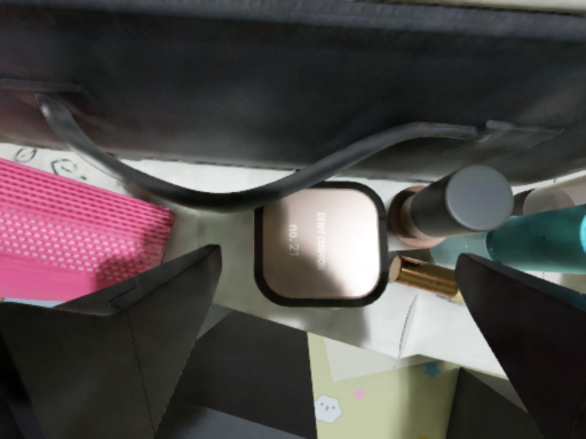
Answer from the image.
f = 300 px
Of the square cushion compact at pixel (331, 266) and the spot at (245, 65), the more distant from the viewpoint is the square cushion compact at pixel (331, 266).
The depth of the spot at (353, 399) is 59 centimetres.
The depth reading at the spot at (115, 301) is 6 centimetres.
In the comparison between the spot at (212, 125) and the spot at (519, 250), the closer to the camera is the spot at (519, 250).
